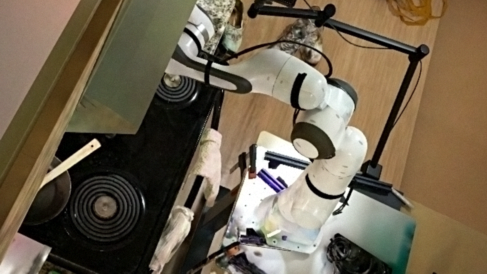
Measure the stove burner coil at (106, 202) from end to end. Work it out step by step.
Real size ~ 19.1 cm
Edge pixels: (91, 238), (118, 175)
Apparent size = sqrt((118 - 91)**2 + (238 - 175)**2) = 69 px
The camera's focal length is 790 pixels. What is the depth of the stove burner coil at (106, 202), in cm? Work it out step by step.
Depth = focal length * real size / apparent size = 790 * 19.1 / 69 = 218.7 cm
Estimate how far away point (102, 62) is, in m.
1.388
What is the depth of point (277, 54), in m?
1.883
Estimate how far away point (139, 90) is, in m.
1.479
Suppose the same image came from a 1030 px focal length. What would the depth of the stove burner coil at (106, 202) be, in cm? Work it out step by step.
Depth = focal length * real size / apparent size = 1030 * 19.1 / 69 = 285.1 cm
